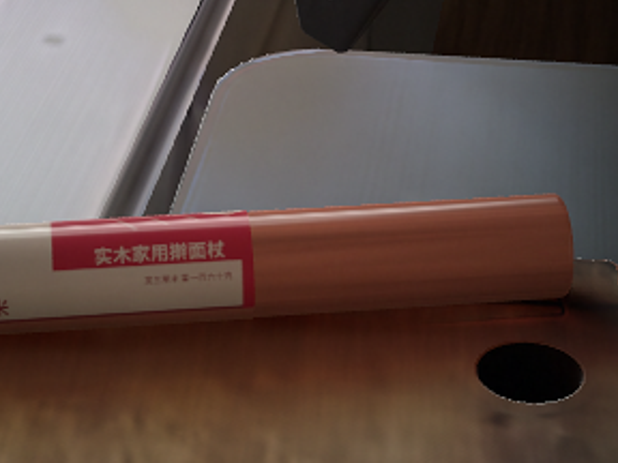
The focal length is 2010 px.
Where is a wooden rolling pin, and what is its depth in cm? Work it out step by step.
Position in the image: (43, 266)
Edges: (84, 221), (91, 327)
Span in the image = √((91 - 84)² + (327 - 221)²) = 106 px
True span ≈ 3.1 cm
Depth = focal length · true span / span in the image = 2010 · 3.1 / 106 = 58.8 cm
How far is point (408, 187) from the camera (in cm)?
70.9
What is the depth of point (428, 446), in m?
0.535
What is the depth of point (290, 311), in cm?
58.3
